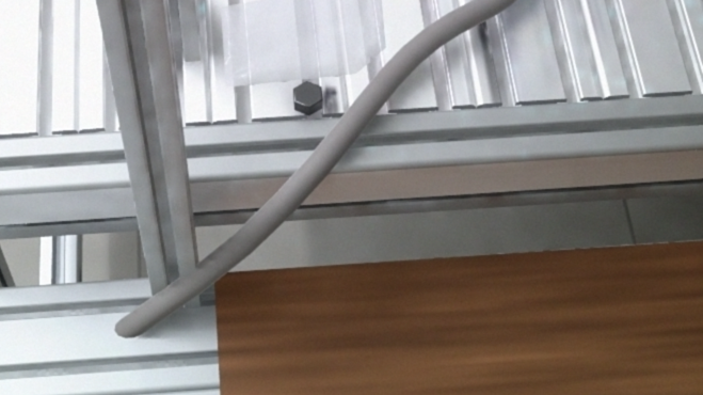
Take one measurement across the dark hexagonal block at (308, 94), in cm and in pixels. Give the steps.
True size: about 2.1 cm
Edges: (308, 82), (308, 116)
Size in pixels = 116 - 82 = 34 px
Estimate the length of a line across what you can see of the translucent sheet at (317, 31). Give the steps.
True size: about 10.1 cm
Edges: (223, 42), (383, 25)
Size in pixels = sqrt((383 - 223)^2 + (42 - 25)^2) = 161 px
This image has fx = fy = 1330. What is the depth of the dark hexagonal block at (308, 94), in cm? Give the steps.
Depth = focal length * true size / size in pixels = 1330 * 2.1 / 34 = 82.1 cm
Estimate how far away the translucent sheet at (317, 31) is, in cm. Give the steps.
Depth = focal length * true size / size in pixels = 1330 * 10.1 / 161 = 83.4 cm
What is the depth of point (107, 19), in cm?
58.9
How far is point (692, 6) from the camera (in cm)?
85.2
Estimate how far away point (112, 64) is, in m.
0.618
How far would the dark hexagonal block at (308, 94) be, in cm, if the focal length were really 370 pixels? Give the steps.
Depth = focal length * true size / size in pixels = 370 * 2.1 / 34 = 22.9 cm
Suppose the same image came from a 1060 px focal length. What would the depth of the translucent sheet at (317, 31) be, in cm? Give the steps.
Depth = focal length * true size / size in pixels = 1060 * 10.1 / 161 = 66.5 cm
